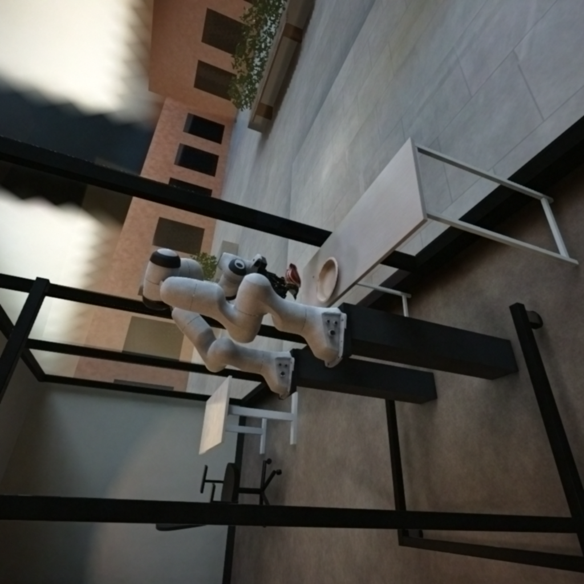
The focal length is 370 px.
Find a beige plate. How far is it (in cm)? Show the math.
Pixel: (327, 276)
Edges: (322, 302), (333, 257)
Span in the image = sqrt((333 - 322)^2 + (302 - 257)^2) = 46 px
Physical span: about 21.8 cm
Depth = focal length * physical span / span in the image = 370 * 21.8 / 46 = 175.3 cm
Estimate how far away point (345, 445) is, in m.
2.741
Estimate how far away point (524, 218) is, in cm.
170.4
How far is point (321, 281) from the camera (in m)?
1.845
